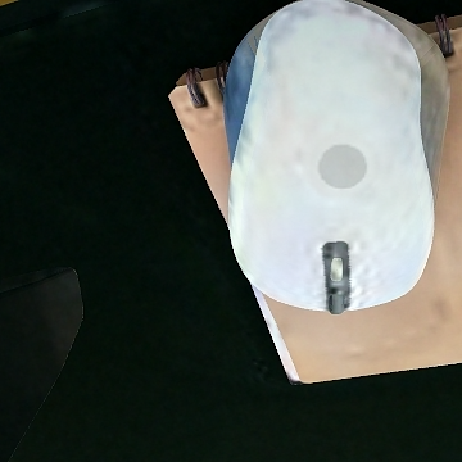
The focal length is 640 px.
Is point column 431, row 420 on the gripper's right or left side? right
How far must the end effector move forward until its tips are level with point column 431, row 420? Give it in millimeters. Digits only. 136
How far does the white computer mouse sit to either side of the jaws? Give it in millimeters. right: 4
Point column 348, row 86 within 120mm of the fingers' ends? yes
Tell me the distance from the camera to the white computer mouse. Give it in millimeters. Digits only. 143
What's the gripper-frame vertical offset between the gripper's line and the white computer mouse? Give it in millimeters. up: 18
